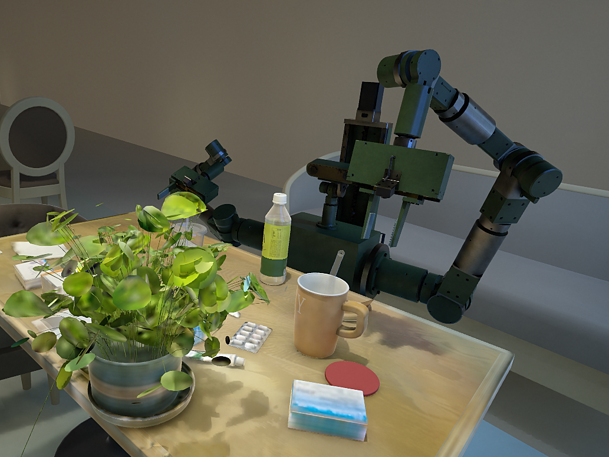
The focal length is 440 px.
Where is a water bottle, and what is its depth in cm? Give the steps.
Location: (276, 232)
Opposite edges: (271, 284), (279, 204)
Apparent span = √((279 − 271)² + (284 − 204)²) = 80 px
Actual span ≈ 19.1 cm
Depth = focal length × actual span / apparent span = 440 × 19.1 / 80 = 105.0 cm
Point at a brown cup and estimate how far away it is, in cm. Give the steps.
Location: (321, 335)
Opposite edges: (328, 356), (333, 280)
Apparent span = √((333 − 328)² + (356 − 280)²) = 76 px
Actual span ≈ 13.4 cm
Depth = focal length × actual span / apparent span = 440 × 13.4 / 76 = 77.6 cm
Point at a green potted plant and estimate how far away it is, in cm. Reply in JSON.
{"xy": [147, 352], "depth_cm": 59.2}
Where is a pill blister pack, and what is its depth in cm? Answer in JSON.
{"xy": [246, 341], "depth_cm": 80.1}
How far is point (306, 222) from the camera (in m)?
1.334
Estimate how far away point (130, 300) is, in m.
0.455
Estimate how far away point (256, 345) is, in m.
0.789
